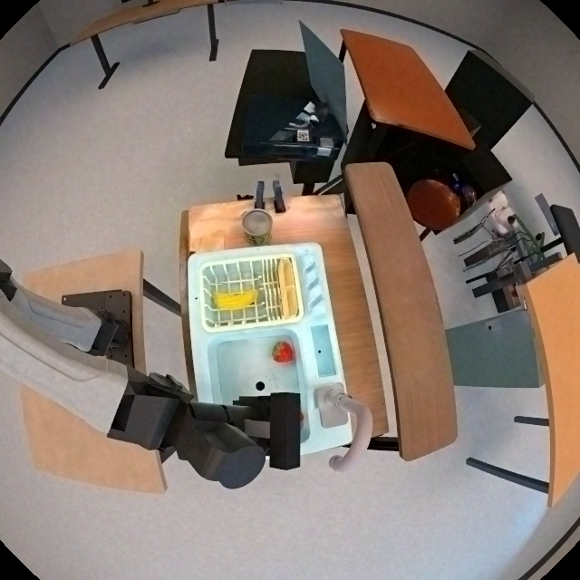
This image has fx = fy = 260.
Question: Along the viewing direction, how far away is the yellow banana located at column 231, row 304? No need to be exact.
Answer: 48 cm.

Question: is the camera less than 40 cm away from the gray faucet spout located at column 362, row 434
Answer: Yep.

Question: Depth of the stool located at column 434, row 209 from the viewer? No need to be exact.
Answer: 103 cm.

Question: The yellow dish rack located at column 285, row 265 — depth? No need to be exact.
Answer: 51 cm.

